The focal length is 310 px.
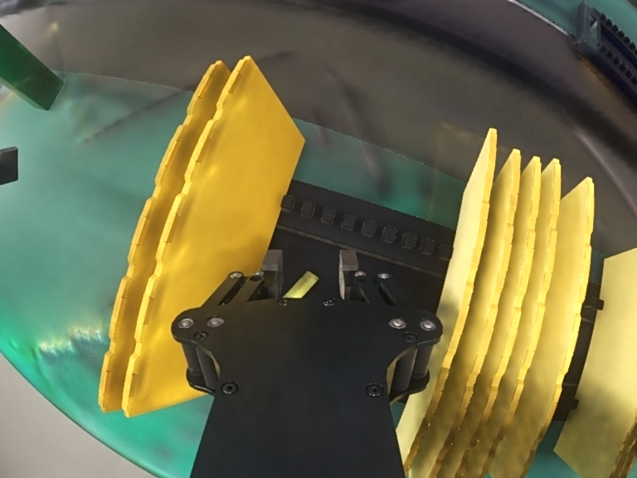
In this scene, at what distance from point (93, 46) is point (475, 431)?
598 mm

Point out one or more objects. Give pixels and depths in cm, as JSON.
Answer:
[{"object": "black rack", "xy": [605, 41], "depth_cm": 30.7}, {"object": "yellow board", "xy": [464, 287], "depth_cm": 14.1}]

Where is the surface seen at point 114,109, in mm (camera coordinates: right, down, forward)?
(-243, -153, 293)

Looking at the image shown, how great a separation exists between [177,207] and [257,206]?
0.250ft

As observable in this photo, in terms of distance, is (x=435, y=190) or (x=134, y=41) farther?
(x=134, y=41)

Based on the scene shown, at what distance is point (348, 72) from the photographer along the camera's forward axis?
0.298 meters

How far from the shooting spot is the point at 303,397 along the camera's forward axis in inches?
2.69

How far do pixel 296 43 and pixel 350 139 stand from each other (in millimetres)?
139

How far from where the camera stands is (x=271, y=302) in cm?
10.9

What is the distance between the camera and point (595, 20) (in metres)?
0.293

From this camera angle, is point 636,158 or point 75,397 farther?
point 636,158

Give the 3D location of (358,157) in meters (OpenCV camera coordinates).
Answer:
(0.037, -0.076, 0.282)

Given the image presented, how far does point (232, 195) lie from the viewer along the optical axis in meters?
0.184

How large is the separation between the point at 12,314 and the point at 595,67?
0.937 m

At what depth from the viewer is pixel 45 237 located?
271 millimetres

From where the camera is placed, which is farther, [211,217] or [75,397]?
[75,397]

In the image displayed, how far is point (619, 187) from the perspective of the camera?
28.2 cm

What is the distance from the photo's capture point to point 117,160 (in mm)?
283
